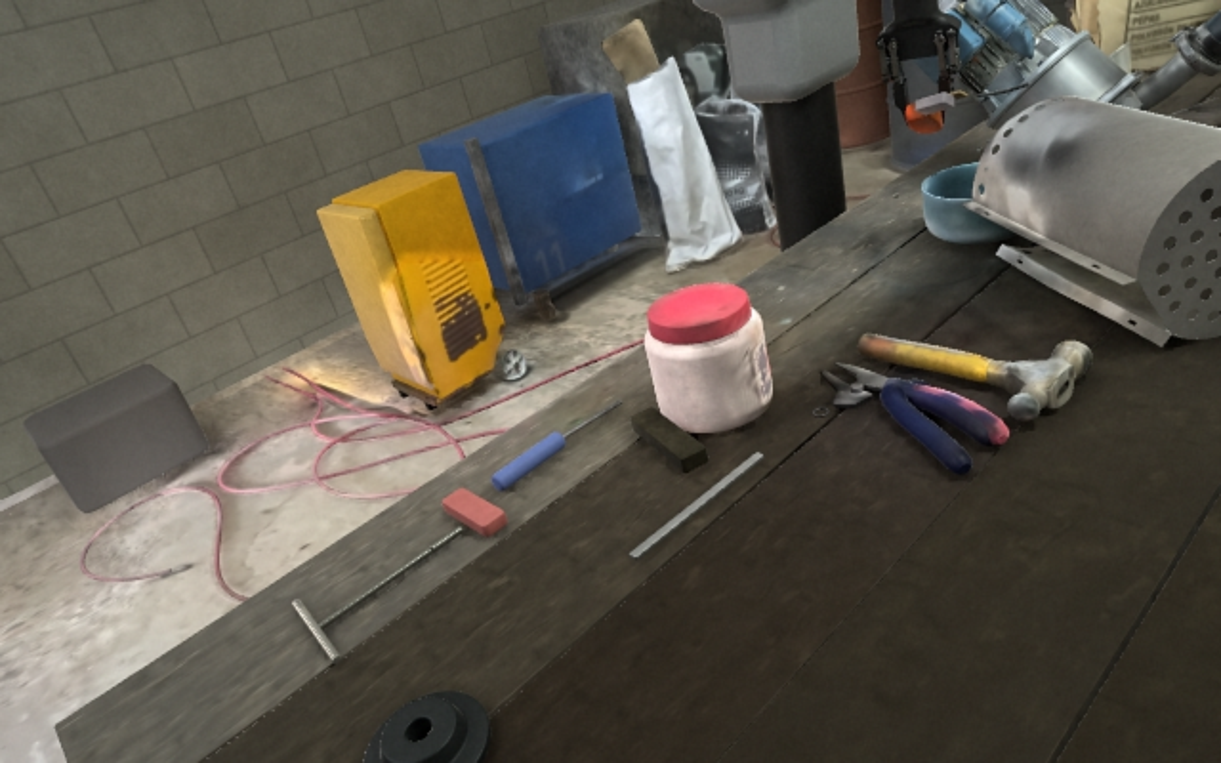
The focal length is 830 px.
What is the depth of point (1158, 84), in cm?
108.3
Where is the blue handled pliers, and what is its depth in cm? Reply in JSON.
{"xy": [991, 428], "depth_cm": 68.6}
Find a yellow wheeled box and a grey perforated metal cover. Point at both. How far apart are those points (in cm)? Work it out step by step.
Yellow wheeled box: pixel (439, 285), depth ≈ 271.8 cm
Grey perforated metal cover: pixel (1160, 206), depth ≈ 69.6 cm
Difference in the image plane ≈ 103.6 cm
Depth difference = 271.8 - 69.6 = 202.2 cm
Distance = sqrt(difference in the image plane^2 + depth difference^2) = sqrt(103.6^2 + 202.2^2) = 227.2 cm
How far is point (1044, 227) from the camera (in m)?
0.83
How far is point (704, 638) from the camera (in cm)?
58.9
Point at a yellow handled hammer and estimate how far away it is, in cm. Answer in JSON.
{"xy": [1069, 363], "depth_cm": 73.1}
